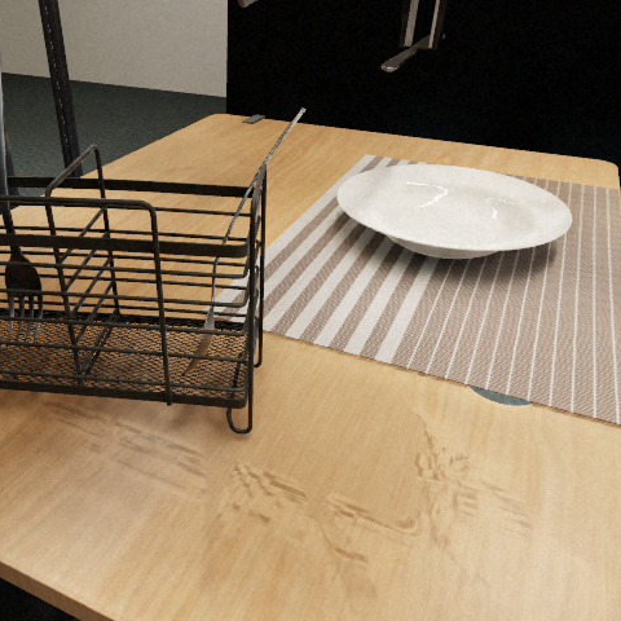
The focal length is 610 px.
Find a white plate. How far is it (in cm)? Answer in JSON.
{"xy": [382, 196], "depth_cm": 62.1}
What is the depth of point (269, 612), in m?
0.265
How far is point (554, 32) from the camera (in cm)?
152.8
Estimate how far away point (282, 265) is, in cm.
53.8
